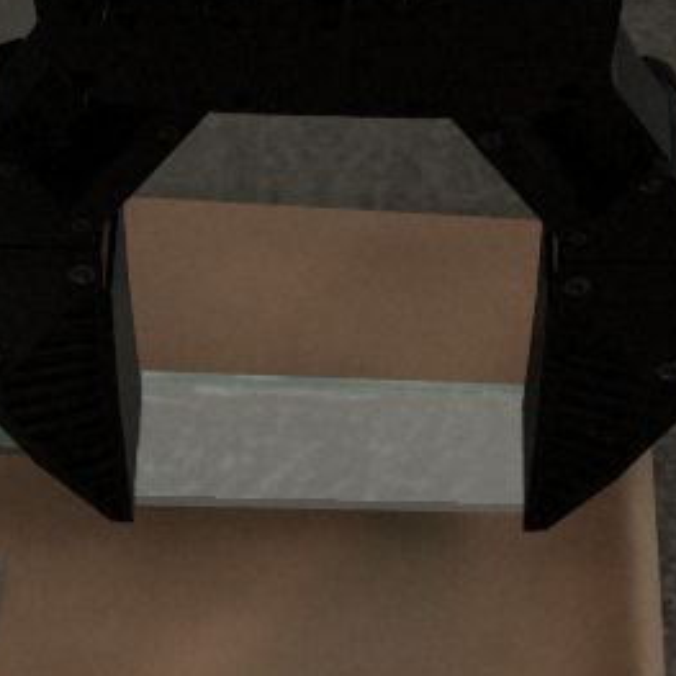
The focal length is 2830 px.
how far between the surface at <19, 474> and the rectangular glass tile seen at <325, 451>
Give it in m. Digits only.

0.06

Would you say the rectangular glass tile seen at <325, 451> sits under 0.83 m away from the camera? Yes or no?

Yes

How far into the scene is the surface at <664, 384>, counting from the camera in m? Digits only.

0.48

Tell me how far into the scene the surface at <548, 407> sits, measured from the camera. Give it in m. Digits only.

0.48

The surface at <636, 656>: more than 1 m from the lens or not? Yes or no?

No

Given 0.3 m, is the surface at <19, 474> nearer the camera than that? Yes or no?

No

